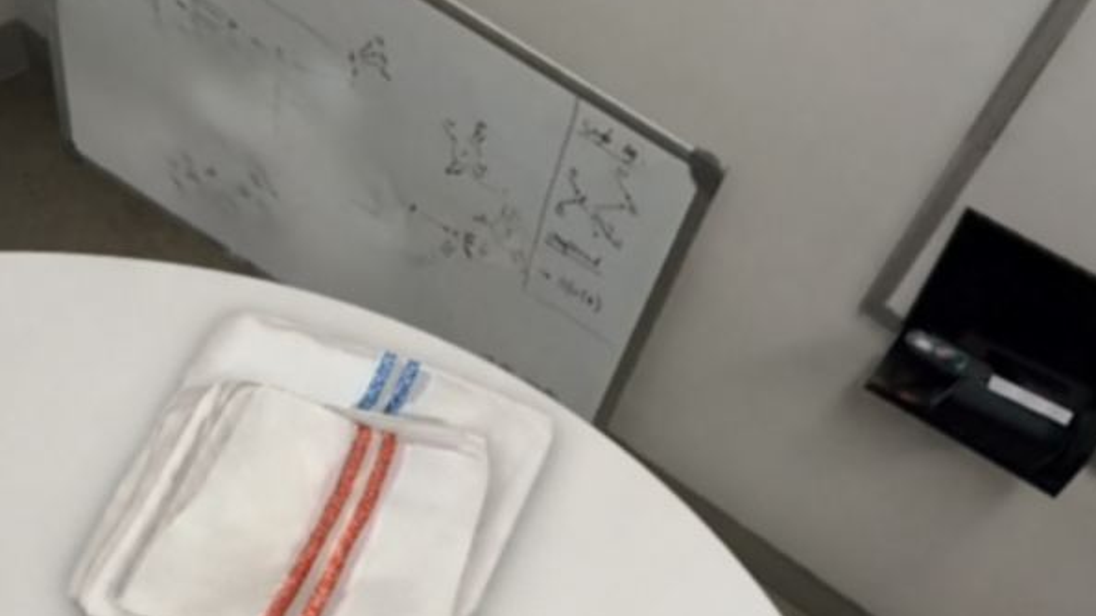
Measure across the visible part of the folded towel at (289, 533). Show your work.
Actual size ≈ 17.3 cm
Edges: (133, 492), (461, 578)
Size in pixels = √((461 − 133)² + (578 − 492)²) = 339 px
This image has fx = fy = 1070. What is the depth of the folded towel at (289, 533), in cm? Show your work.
Depth = focal length × actual size / size in pixels = 1070 × 17.3 / 339 = 54.6 cm
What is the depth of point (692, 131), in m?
1.080
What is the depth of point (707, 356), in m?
1.274
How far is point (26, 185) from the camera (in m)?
1.515
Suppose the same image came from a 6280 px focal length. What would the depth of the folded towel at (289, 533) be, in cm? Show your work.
Depth = focal length × actual size / size in pixels = 6280 × 17.3 / 339 = 320.5 cm
